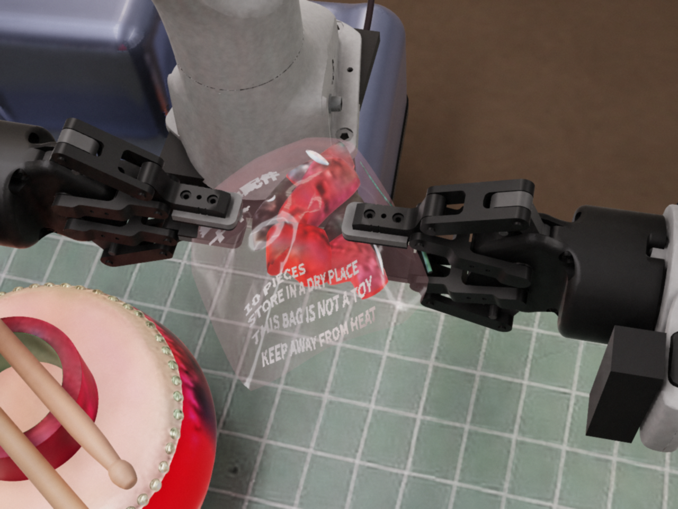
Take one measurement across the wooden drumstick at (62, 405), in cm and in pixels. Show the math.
True size ≈ 1.6 cm
Edges: (53, 414), (72, 397)
Apparent size = √((72 − 53)² + (414 − 397)²) = 25 px
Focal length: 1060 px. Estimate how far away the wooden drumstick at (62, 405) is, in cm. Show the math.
Depth = focal length × true size / apparent size = 1060 × 1.6 / 25 = 67.8 cm
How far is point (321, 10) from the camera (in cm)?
98.9
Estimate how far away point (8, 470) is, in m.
0.70
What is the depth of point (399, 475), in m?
0.84
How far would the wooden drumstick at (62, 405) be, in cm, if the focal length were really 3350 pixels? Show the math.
Depth = focal length × true size / apparent size = 3350 × 1.6 / 25 = 214.4 cm
